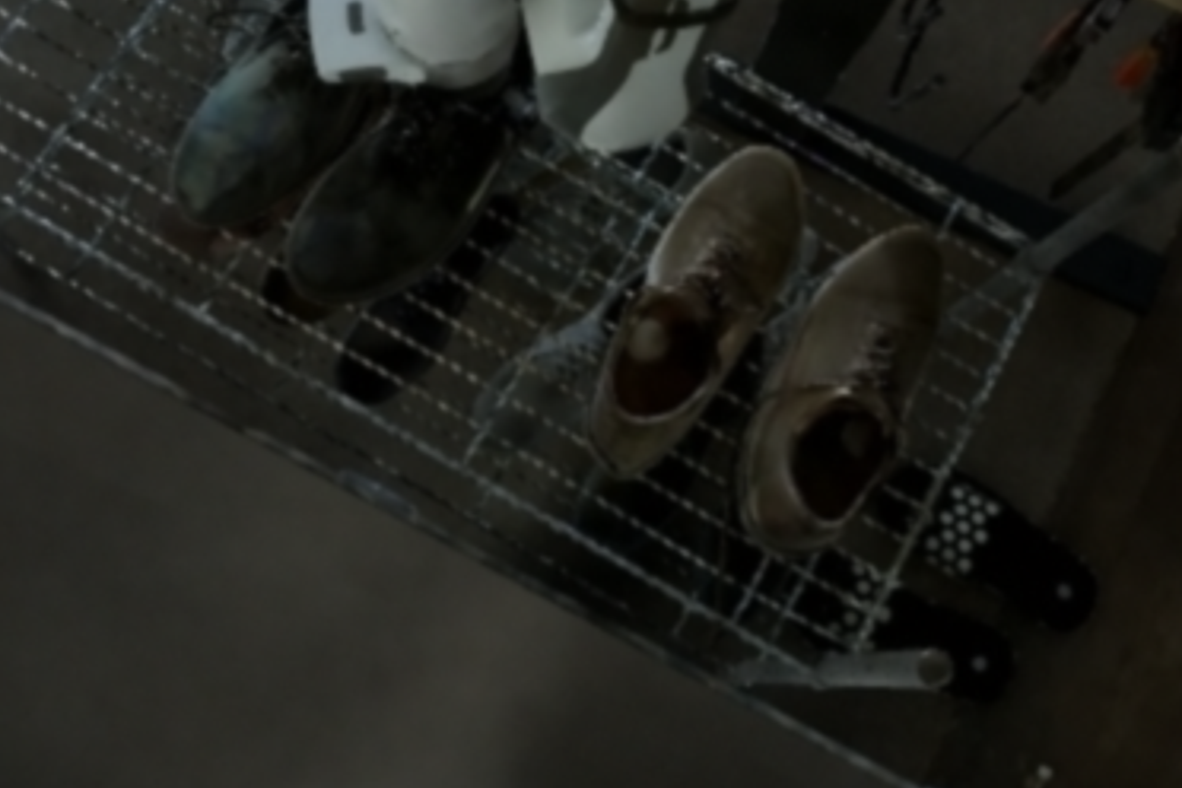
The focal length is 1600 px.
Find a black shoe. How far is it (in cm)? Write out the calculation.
Position in the image: (405, 233)
Opposite edges: (339, 159), (450, 253)
Apparent size = √((450 − 339)² + (253 − 159)²) = 145 px
Actual size ≈ 11.2 cm
Distance = focal length × actual size ÷ apparent size = 1600 × 11.2 ÷ 145 = 123.6 cm
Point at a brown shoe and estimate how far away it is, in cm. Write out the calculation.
Position in the image: (834, 360)
Opposite edges: (764, 549), (933, 232)
Apparent size = √((933 − 764)² + (549 − 232)²) = 359 px
Actual size ≈ 28.3 cm
Distance = focal length × actual size ÷ apparent size = 1600 × 28.3 ÷ 359 = 126.1 cm
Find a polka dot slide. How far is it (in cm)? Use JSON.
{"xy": [1040, 573], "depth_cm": 184.6}
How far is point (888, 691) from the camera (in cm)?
180.4
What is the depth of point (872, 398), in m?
1.18
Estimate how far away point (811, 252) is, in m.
1.84
